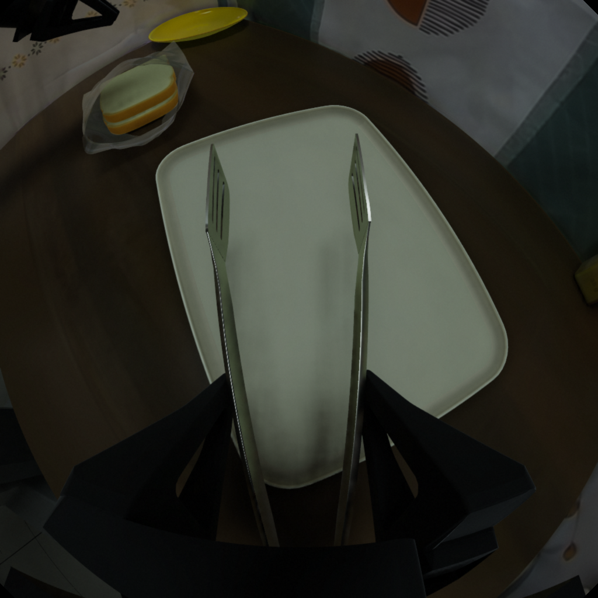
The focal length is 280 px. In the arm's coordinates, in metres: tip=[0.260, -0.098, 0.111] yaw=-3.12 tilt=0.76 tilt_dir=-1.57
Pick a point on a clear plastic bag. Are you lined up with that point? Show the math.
Clear plastic bag: at (105, 138)
Going straight down, the gripper lands at: (294, 384)
Gap right in the picture ≈ -0.226 m
Gap up in the picture ≈ 0.252 m
Picture right, in the arm's axes = (cos(yaw), sin(yaw)) = (cos(-3.12), sin(-3.12)) = (-1.000, -0.022)
Picture up, in the arm's axes = (-sin(yaw), cos(yaw)) = (0.022, -1.000)
Move = gap right × picture right + gap up × picture up = -0.226 × (-1.000, -0.022) + 0.252 × (0.022, -1.000) = (0.232, -0.247) m
New position = tip + move = (0.260, -0.098) + (0.232, -0.247) = (0.492, -0.345) m
Length of the move = √(0.232² + (-0.247)²) = 0.339 m
Lined up (within 0.02 m)? 0.339 ≥ 0.02, so no
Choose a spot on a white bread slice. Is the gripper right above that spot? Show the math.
White bread slice: at (152, 113)
Going straight down, the gripper lands at: (294, 384)
Gap right in the picture ≈ -0.171 m
Gap up in the picture ≈ 0.284 m
Picture right, in the arm's axes = (cos(yaw), sin(yaw)) = (cos(-3.12), sin(-3.12)) = (-1.000, -0.022)
Picture up, in the arm's axes = (-sin(yaw), cos(yaw)) = (0.022, -1.000)
Move = gap right × picture right + gap up × picture up = -0.171 × (-1.000, -0.022) + 0.284 × (0.022, -1.000) = (0.177, -0.280) m
New position = tip + move = (0.260, -0.098) + (0.177, -0.280) = (0.437, -0.378) m
Length of the move = √(0.177² + (-0.280)²) = 0.331 m
Lined up (within 0.02 m)? 0.331 ≥ 0.02, so no
